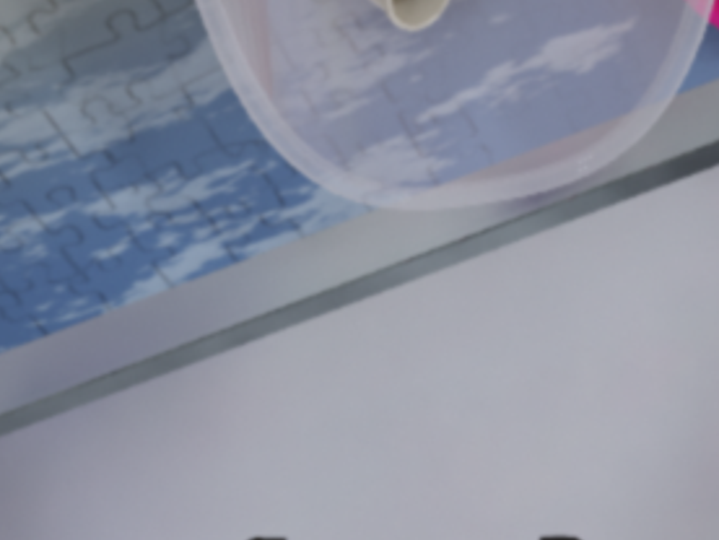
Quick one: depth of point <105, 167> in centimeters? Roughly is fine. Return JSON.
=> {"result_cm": 32}
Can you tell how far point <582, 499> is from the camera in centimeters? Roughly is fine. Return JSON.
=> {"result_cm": 30}
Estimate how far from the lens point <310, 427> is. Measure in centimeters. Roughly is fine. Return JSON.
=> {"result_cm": 34}
